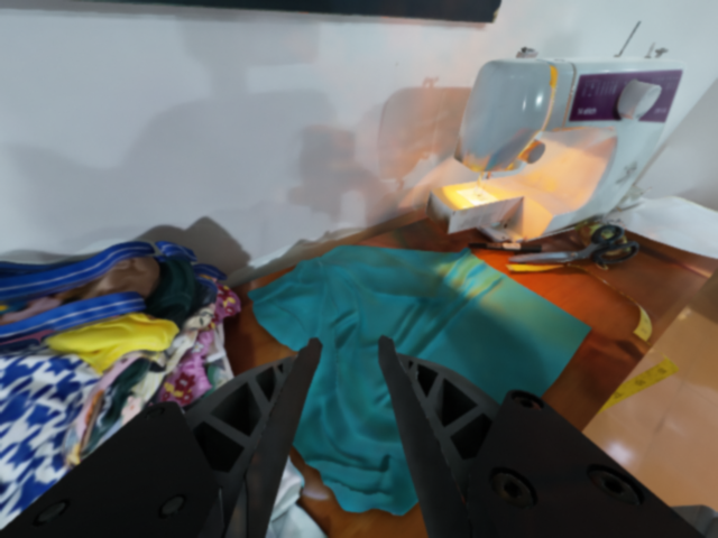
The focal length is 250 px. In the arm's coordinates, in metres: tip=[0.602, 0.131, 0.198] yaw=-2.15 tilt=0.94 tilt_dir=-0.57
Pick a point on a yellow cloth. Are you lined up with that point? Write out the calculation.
Yellow cloth: pixel (107, 339)
Spot straight below the gripper: (346, 443)
Error right in the image ~ -0.208 m
Error up in the image ~ 0.061 m
Image right, in the arm's axes = (cos(yaw), sin(yaw)) = (cos(-2.15), sin(-2.15)) = (-0.547, -0.837)
Image up, in the arm's axes = (-sin(yaw), cos(yaw)) = (0.837, -0.547)
Move = error right * image right + error up * image up = -0.208 * (-0.547, -0.837) + 0.061 * (0.837, -0.547) = (0.165, 0.141) m
New position = tip + move = (0.602, 0.131) + (0.165, 0.141) = (0.767, 0.272) m
Distance to move = sqrt(0.165**2 + 0.141**2) = 0.217 m
Lined up (within 0.02 m)? 0.217 >= 0.02, so no
